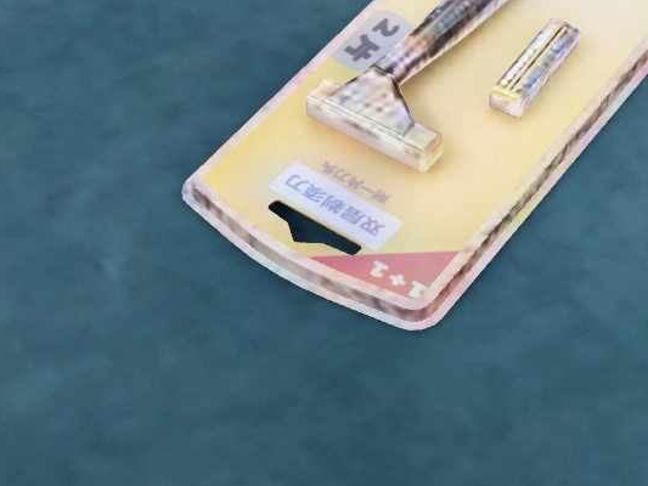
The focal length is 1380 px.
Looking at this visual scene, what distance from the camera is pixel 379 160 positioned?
1.469 ft

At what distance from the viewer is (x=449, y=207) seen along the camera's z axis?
43.4 centimetres

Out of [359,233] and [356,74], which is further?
[356,74]

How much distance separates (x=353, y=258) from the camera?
42.3 cm

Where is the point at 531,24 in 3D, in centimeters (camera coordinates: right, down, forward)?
(7.3, -7.7, 48.6)

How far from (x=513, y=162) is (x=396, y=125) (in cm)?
4.0

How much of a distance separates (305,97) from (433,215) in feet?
0.20

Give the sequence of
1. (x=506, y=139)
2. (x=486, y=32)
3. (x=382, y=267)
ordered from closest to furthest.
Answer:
(x=382, y=267)
(x=506, y=139)
(x=486, y=32)

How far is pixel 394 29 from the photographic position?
487 mm

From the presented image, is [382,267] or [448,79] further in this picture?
[448,79]

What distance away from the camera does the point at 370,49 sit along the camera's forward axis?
482 millimetres

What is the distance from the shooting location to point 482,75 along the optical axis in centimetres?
47.1

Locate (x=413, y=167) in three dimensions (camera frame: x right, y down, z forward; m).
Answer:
(0.029, -0.024, 0.442)

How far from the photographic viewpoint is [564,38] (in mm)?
469

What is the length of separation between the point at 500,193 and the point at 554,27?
2.86 inches

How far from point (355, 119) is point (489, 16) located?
0.253 ft

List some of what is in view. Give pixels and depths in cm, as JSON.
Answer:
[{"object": "yellow razor package", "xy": [463, 101], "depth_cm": 46.3}]

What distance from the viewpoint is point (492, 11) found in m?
0.48
